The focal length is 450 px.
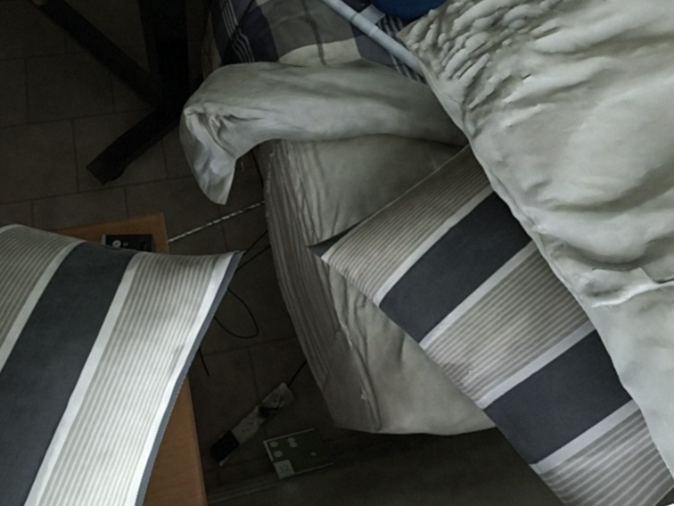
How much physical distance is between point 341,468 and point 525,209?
2.780 ft

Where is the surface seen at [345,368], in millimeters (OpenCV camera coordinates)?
(4, 180, 746)

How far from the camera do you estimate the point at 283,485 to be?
3.431 feet

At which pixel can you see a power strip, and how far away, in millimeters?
(254, 425), 1154 millimeters

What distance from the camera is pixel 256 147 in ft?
4.722

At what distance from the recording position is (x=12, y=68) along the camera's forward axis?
4.203 ft

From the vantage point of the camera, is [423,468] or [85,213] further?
[85,213]

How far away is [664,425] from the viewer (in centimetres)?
40.5

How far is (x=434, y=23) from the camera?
0.546 m

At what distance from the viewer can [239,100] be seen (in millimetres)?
712

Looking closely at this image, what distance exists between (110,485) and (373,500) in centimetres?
53.5

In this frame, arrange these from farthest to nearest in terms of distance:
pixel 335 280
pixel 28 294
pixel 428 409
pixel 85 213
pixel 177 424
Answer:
pixel 85 213
pixel 335 280
pixel 428 409
pixel 177 424
pixel 28 294

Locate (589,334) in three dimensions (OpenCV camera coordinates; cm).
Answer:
(23.6, 7.6, 50.5)

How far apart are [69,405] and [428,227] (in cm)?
43.0

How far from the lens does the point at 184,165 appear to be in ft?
4.422

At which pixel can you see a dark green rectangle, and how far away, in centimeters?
[300,453], 114.5 centimeters

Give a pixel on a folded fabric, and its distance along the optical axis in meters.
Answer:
[370,106], 0.719 meters

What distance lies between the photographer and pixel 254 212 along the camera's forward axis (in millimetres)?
1365

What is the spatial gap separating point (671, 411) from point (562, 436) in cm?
13.0

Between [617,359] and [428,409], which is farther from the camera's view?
[428,409]
